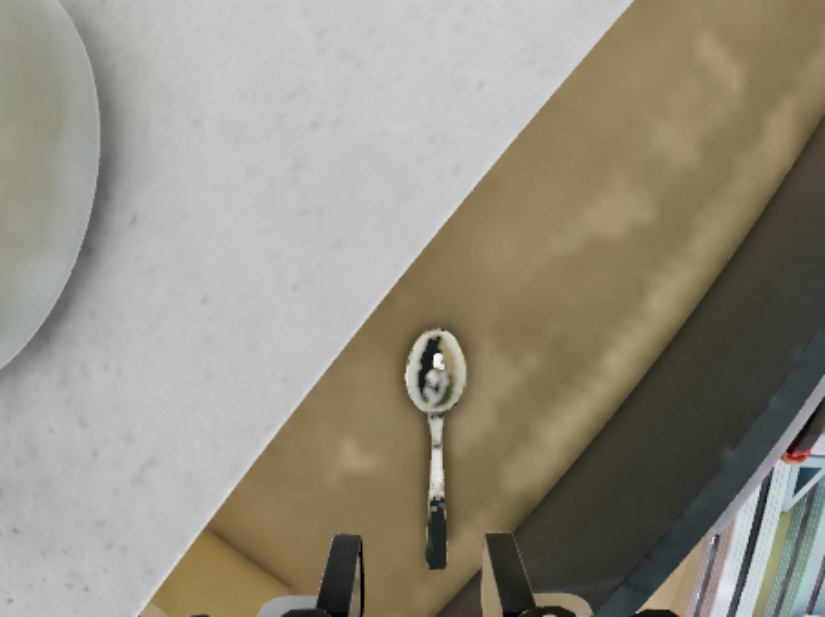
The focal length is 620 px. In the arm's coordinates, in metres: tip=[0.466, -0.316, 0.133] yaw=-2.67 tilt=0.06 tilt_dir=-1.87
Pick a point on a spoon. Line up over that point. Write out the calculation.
Spoon: at (434, 363)
Where the gripper would land: (401, 397)
Gap right in the picture ≈ 0.020 m
Gap up in the picture ≈ 0.021 m
Picture right, in the arm's axes = (cos(yaw), sin(yaw)) = (cos(-2.67), sin(-2.67)) = (-0.891, -0.454)
Picture up, in the arm's axes = (-sin(yaw), cos(yaw)) = (0.454, -0.891)
Move = gap right · picture right + gap up · picture up = 0.020 · (-0.891, -0.454) + 0.021 · (0.454, -0.891) = (-0.008, -0.028) m
Target = tip + move = (0.466, -0.316) + (-0.008, -0.028) = (0.458, -0.344) m
Distance to move = √((-0.008)² + (-0.028)²) = 0.029 m
Already lined up (within 0.02 m)? 0.029 ≥ 0.02, so no
